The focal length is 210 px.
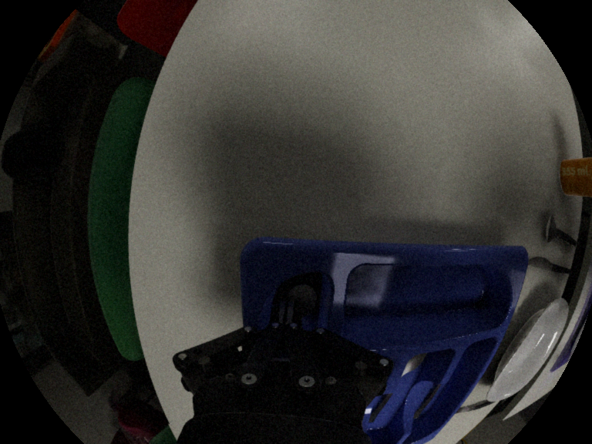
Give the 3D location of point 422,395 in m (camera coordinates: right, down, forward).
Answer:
(0.183, 0.252, 0.193)

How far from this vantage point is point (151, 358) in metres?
0.233

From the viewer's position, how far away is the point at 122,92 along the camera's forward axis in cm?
17.1

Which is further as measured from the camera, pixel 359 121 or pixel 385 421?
pixel 385 421

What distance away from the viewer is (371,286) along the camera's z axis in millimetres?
182

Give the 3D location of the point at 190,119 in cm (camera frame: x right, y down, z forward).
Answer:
(-10.9, -10.5, 18.1)

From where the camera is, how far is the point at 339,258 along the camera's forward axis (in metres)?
0.136

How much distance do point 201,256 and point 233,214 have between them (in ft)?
0.185

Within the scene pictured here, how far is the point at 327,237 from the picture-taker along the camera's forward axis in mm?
182

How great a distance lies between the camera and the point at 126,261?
257mm

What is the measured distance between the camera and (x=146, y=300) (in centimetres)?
21.5

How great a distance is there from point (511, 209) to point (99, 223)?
532mm

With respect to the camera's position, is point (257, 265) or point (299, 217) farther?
point (299, 217)

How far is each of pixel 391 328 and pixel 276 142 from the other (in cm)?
19.9

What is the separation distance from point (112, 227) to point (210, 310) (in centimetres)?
20.0

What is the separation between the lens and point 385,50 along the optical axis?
0.152 m

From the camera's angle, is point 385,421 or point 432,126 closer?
point 432,126
